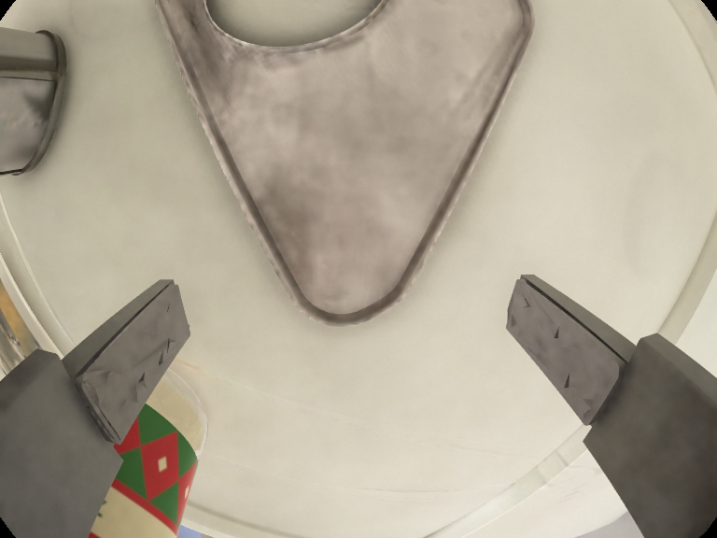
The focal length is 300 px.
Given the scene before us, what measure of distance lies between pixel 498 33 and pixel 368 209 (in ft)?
0.295

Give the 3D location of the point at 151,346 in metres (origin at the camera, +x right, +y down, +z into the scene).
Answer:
(-0.043, 0.016, 0.051)

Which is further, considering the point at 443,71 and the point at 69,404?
the point at 443,71

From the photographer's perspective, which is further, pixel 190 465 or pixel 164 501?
pixel 190 465

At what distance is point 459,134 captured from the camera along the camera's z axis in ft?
0.322

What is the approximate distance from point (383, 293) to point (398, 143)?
5.8 cm

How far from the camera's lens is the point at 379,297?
4.72 inches

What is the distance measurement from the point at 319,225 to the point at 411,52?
0.070 m

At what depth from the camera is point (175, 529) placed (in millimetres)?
75

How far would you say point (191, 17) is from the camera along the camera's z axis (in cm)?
7.1

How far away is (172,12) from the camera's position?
2.82 inches

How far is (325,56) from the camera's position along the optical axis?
8.0 cm

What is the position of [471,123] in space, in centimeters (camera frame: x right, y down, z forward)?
(4.2, -5.4, 9.7)

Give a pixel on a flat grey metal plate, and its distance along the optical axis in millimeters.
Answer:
[343, 235], 108 millimeters

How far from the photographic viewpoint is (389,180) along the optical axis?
101 millimetres

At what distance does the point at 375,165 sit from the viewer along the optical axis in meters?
0.098

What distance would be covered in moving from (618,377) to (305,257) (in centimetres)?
10.2

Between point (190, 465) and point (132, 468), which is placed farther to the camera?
point (190, 465)
